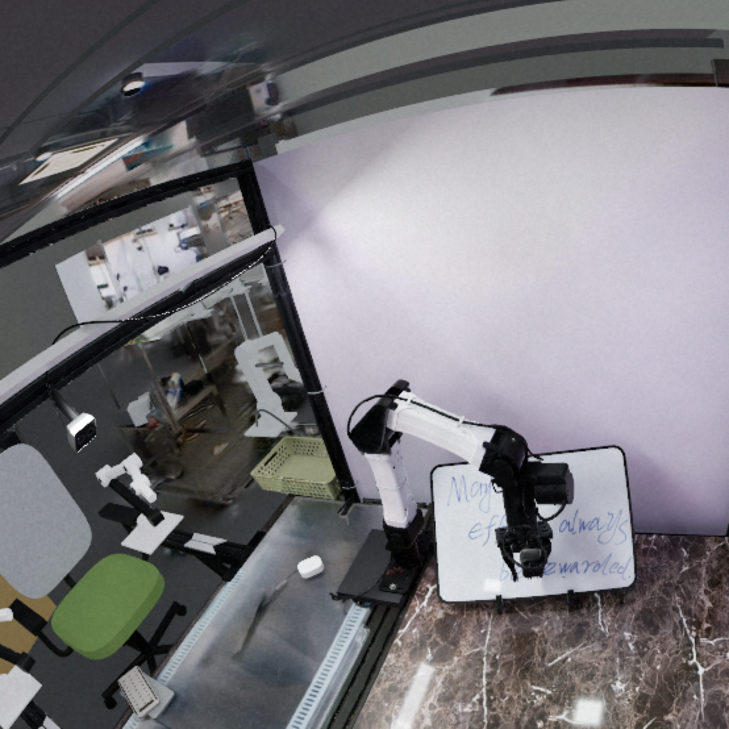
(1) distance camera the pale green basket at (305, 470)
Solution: approx. 156.5 cm
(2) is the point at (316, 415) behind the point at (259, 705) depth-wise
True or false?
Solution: true
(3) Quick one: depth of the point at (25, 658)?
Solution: approx. 86.1 cm
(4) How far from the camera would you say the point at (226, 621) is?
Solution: approx. 105.2 cm
